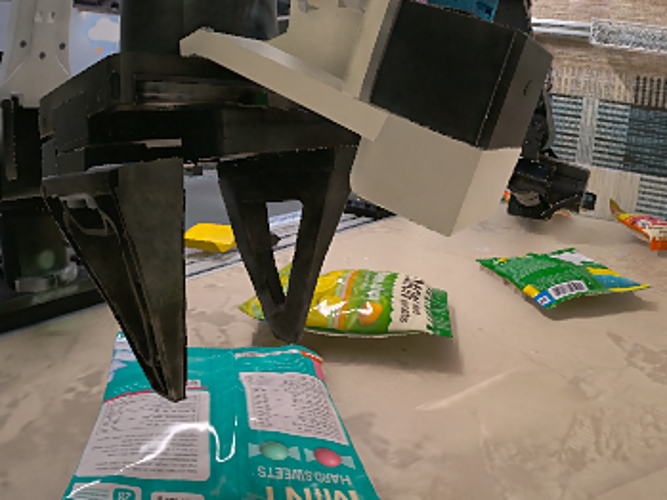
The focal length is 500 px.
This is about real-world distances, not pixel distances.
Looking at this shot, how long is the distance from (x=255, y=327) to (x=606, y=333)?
294mm

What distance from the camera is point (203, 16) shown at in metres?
0.13

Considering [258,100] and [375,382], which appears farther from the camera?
[375,382]

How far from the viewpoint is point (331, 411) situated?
250 millimetres

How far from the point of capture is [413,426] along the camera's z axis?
267mm

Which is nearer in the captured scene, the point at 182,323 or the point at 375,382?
the point at 182,323

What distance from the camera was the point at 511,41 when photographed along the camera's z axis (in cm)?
8.4

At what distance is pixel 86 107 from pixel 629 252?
2.334ft

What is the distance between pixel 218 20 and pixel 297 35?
0.091ft

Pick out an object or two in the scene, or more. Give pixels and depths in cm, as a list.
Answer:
- green snack bag (555, 273): 45.9 cm

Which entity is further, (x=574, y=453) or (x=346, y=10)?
(x=574, y=453)

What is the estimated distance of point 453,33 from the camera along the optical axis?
90 millimetres

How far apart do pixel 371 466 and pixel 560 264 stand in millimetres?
337

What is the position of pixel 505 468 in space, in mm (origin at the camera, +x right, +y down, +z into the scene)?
(83, 114, 227)

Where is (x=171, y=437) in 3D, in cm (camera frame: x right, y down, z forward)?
(-7.3, 8.2, 20.1)

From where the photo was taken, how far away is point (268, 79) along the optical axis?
113 mm

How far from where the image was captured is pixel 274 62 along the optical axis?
0.11 m

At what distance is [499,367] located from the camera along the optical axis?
330 mm
